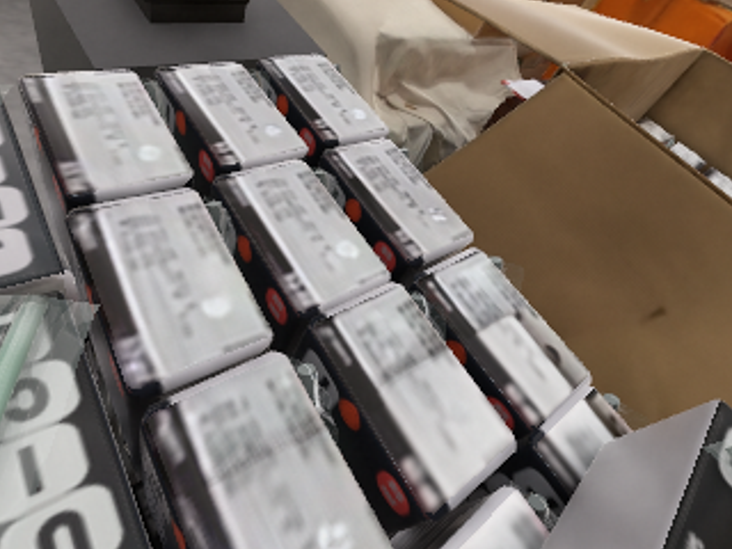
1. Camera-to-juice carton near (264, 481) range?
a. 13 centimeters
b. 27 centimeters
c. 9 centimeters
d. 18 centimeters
c
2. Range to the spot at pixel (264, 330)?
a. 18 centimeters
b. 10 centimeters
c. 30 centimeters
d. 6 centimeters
b
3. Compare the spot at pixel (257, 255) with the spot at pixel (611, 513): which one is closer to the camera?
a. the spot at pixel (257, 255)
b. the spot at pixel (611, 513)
b
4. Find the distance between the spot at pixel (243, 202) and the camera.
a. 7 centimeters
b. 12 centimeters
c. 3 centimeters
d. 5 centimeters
b
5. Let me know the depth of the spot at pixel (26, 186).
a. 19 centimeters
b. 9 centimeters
b
